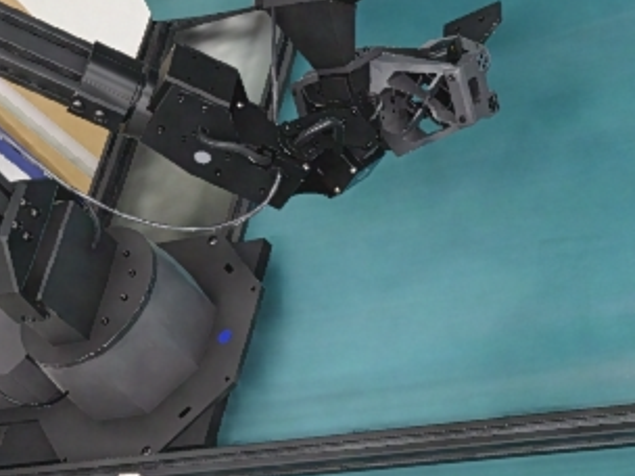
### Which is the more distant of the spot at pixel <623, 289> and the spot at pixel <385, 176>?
spot at pixel <385, 176>

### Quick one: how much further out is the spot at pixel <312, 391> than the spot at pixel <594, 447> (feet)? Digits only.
0.7

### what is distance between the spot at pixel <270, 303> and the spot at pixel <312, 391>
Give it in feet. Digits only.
0.3

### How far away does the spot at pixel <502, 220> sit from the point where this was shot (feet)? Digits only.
4.4

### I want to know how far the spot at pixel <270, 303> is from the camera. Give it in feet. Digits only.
4.7

